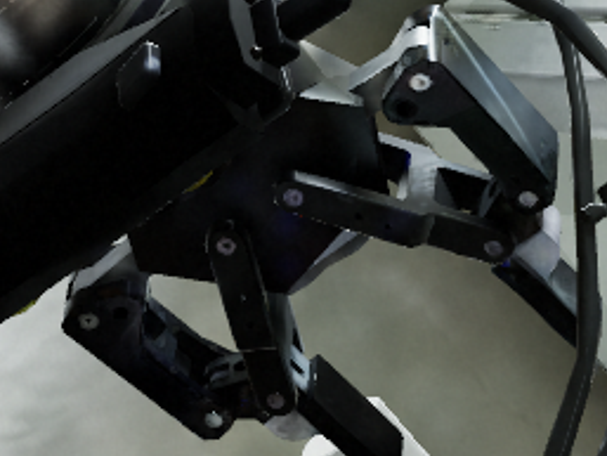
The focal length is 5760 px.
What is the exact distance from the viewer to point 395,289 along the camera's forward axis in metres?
2.035

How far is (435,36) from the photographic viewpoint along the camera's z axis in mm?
1551

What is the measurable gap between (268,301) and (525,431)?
0.473 meters

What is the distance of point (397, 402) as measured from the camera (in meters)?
2.037

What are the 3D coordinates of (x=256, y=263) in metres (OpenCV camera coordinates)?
(-0.013, 0.010, 1.584)

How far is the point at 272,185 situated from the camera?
1572 mm

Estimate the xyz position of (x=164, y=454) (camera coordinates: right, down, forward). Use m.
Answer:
(-0.049, 0.079, 2.008)

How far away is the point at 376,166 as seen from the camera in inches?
62.00

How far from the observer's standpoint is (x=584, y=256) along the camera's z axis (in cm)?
142.0

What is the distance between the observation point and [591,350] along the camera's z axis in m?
1.414

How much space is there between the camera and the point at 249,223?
1.580 m

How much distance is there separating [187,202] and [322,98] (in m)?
0.051

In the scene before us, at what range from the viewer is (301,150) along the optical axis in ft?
5.134

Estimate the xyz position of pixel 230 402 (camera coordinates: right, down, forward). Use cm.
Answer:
(-2.1, 4.9, 161.8)
